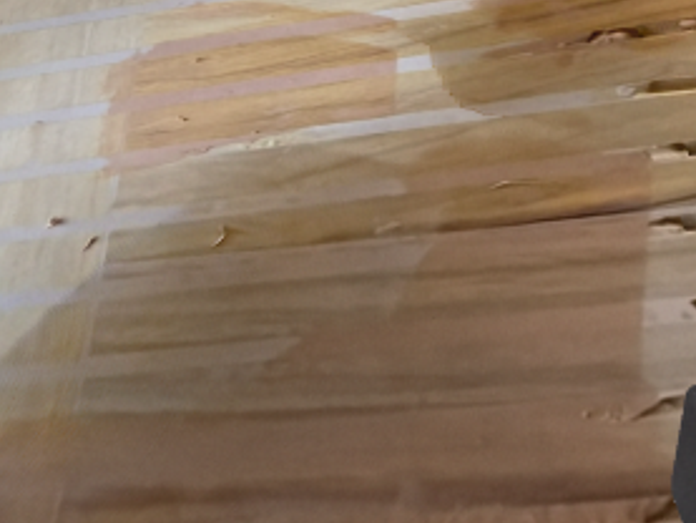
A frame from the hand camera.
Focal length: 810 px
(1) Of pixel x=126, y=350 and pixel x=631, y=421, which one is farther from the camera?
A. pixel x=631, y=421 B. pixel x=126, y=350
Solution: B. pixel x=126, y=350
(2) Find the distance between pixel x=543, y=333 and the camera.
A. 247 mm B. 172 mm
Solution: A. 247 mm
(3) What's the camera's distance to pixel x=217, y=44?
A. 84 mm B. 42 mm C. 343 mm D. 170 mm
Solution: C. 343 mm
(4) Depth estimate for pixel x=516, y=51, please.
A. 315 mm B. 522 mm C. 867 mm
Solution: A. 315 mm
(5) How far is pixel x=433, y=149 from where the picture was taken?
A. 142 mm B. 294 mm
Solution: B. 294 mm
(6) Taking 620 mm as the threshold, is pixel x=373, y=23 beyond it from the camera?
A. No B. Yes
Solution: A. No
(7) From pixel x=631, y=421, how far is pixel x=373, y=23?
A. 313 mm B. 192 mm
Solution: B. 192 mm
